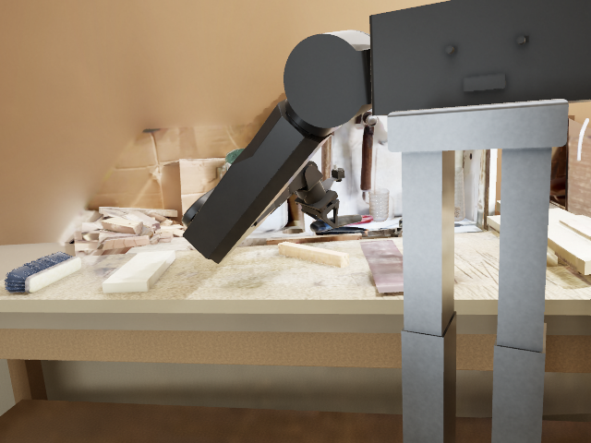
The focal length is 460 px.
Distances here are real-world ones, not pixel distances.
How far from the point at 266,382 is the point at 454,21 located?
1.444m

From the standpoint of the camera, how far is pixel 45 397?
1.633 meters

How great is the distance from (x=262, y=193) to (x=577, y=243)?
2.030 ft

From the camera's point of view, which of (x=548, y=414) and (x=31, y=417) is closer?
(x=31, y=417)

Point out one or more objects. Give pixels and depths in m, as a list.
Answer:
- pale board [140,268]: 1.006 m
- clear ribbed cup [379,210]: 1.409 m
- bristle brush [18,279]: 0.936 m
- wood offcut [111,221]: 1.345 m
- purple sandpaper strip [386,278]: 0.899 m
- pale wooden stick [337,257]: 0.989 m

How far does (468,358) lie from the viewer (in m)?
0.863

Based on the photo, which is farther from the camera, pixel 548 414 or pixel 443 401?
pixel 548 414

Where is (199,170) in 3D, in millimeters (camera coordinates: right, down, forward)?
(-298, -160, 1426)

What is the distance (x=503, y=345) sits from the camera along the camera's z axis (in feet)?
1.494

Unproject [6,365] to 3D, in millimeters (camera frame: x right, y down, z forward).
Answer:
(-1058, 530, 1677)

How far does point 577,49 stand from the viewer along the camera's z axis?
45.1 centimetres

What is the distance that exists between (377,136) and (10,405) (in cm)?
165.3

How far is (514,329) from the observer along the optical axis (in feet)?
1.468

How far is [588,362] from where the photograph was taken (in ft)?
2.721

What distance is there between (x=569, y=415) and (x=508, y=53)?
65.10 inches

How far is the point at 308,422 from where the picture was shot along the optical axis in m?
1.354

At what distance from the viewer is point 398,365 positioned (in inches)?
34.95

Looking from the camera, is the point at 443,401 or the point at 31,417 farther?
the point at 31,417
